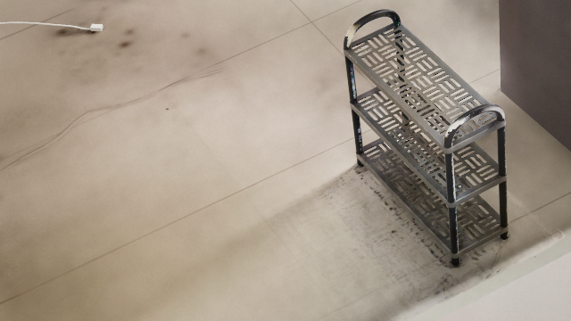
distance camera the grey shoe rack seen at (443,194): From where the picture was taken, the grey shoe rack seen at (443,194) is about 4.32 m away.
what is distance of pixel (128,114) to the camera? As far as I can tell, pixel (128,114) is 5.13 m from the camera.
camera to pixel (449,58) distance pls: Pixel (449,58) lies at roughly 5.15 m from the camera.
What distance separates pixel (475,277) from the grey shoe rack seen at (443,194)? The distance separating pixel (475,277) and the grey shoe rack seen at (443,194) is roughly 0.29 m.
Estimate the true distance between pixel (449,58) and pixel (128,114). From pixel (449,58) to pixel (128,114) it is 1.10 m.
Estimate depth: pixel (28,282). The distance between the lens and pixel (28,282) is 4.62 m.
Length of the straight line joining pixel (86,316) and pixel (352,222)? From pixel (86,316) to pixel (352,222) it is 0.86 m.
